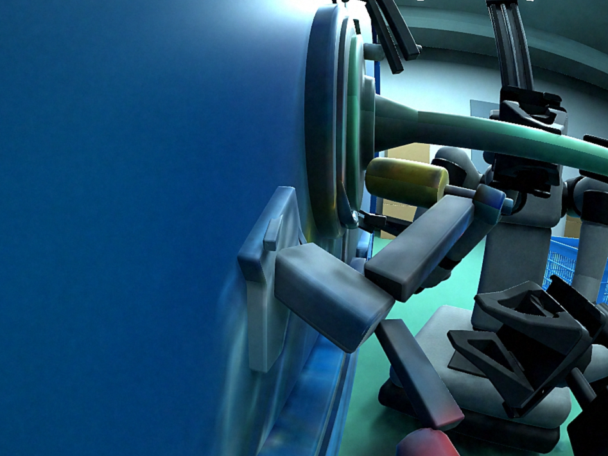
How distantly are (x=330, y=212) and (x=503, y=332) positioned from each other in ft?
0.60

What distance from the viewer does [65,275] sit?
0.071 feet

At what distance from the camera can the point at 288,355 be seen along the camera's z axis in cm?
11.1

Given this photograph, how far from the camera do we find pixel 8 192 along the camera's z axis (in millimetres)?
15

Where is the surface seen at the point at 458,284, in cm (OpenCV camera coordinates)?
(108.2, 39.8, 175.4)

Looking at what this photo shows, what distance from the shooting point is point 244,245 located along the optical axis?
0.06m

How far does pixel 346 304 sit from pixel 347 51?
4.31 inches

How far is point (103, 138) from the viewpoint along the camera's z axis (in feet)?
0.08

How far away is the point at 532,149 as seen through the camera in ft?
0.44

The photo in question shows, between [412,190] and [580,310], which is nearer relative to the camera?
[412,190]

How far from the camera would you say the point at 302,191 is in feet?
0.36

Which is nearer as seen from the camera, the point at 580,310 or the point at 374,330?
the point at 374,330

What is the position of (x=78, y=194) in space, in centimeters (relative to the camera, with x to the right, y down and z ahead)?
(-2.4, -0.3, 2.3)

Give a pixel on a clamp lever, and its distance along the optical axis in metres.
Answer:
(442,416), 0.041 metres

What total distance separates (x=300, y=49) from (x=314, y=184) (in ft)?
0.18

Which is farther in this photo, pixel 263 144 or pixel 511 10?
pixel 511 10

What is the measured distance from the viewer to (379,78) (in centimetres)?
116.7

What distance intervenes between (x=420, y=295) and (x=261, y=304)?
169.8cm
